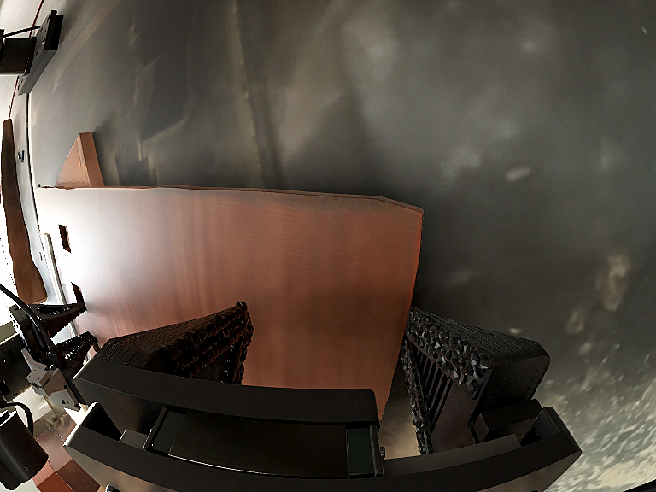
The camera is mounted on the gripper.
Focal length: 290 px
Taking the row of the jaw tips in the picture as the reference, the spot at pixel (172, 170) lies above it.
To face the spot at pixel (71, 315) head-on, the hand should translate 282 mm left and 70 mm down.
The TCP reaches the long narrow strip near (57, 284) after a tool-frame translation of 359 mm left, 58 mm down and 113 mm forward.
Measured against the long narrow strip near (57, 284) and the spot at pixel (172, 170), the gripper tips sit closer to the spot at pixel (172, 170).
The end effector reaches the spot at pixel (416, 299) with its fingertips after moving 46 mm right, 5 mm up and 6 mm forward.
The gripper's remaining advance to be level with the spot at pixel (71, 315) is 68 mm.
